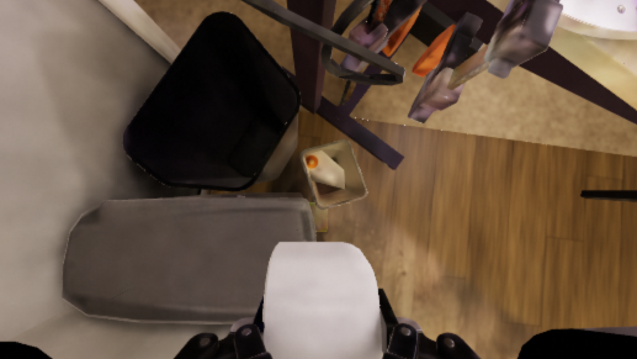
Q: By how much does the camera's distance to the white carton at pixel (330, 174) exceed its distance to the spot at (229, 306), in millimeters?
A: 375
Q: Next: depth of the spot at (350, 121) minus depth of the black waste bin at pixel (180, 141). Measure in millimeters.
A: 279
Q: What is the true 3D distance from the white carton at pixel (330, 174) to the black waste bin at pixel (180, 141), in millimeters?
A: 476
Q: Who's farther from the camera here, the spot at (28, 188) or the spot at (420, 84)?
A: spot at (420, 84)
Q: What is the distance between the camera and the spot at (218, 31), in millimeters?
A: 569
Q: what is distance of the spot at (24, 193) to the camera
Measure in millimeters.
A: 376
Q: Range to the spot at (56, 89), in millimeters?
A: 391
